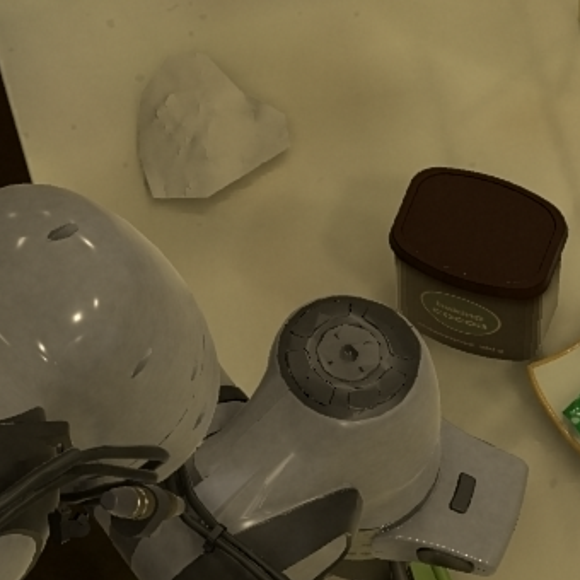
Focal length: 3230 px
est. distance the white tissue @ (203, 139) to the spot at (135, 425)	0.69m
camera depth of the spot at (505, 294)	1.85m
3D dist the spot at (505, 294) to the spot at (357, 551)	0.24m
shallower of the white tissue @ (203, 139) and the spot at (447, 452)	the spot at (447, 452)
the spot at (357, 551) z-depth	1.68m
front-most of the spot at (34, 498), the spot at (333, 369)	the spot at (34, 498)
